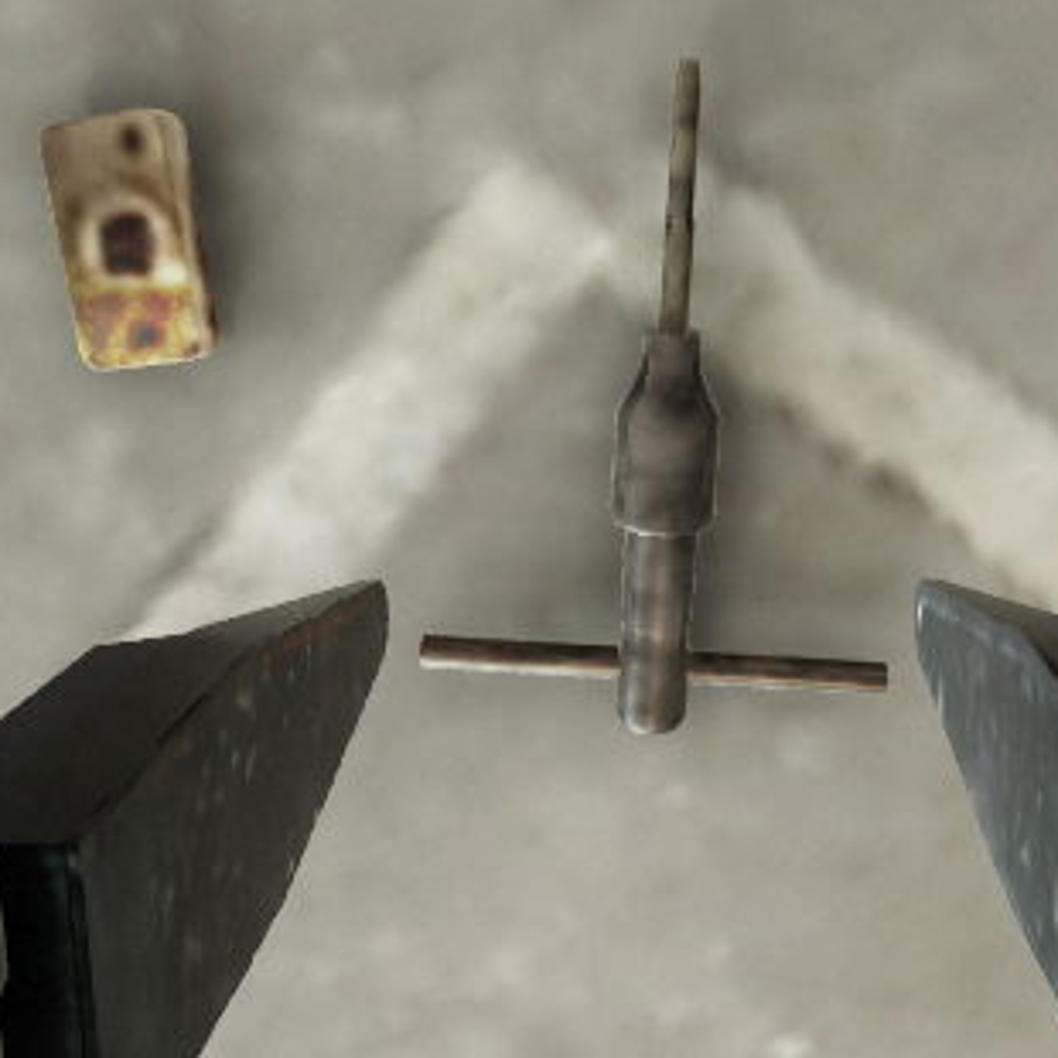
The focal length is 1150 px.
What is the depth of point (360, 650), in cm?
10.5
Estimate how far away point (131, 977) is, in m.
0.06
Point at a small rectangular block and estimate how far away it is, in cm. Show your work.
Pixel: (162, 315)
Edges: (106, 112), (156, 364)
Apparent size = √((156 − 106)² + (364 − 112)²) = 257 px
Physical size ≈ 3.9 cm
Distance = focal length × physical size / apparent size = 1150 × 3.9 / 257 = 17.5 cm
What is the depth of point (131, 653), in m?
0.08
